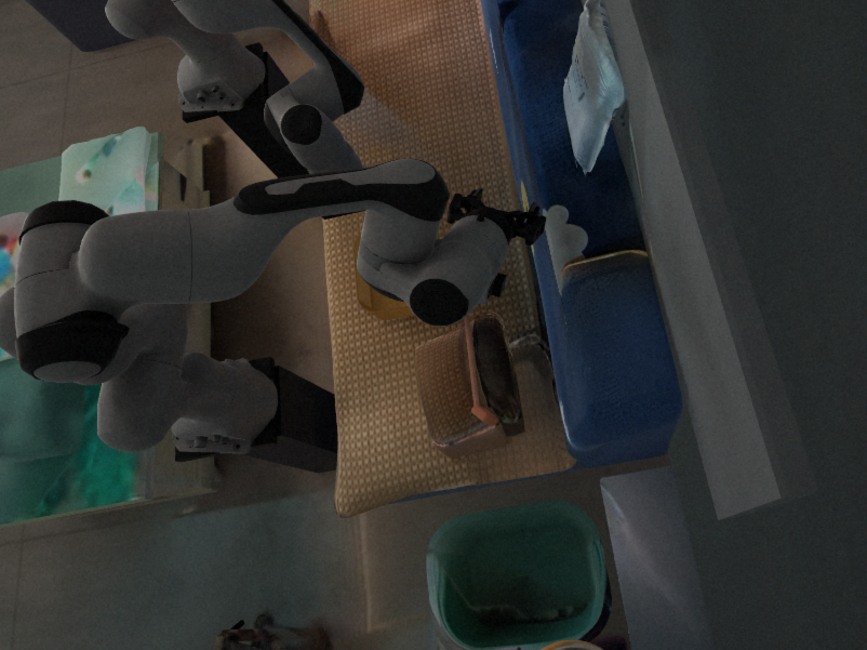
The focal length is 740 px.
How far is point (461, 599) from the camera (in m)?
1.694
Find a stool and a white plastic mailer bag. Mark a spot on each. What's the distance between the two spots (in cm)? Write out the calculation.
Stool: pixel (230, 635), depth ≈ 165.3 cm
White plastic mailer bag: pixel (597, 81), depth ≈ 110.3 cm
Difference in the image plane ≈ 133.7 cm
Depth difference = 165.3 - 110.3 = 55.0 cm
Distance = √(difference in the image plane² + depth difference²) = √(133.7² + 55.0²) = 144.6 cm
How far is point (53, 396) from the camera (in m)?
1.581
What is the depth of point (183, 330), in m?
1.182
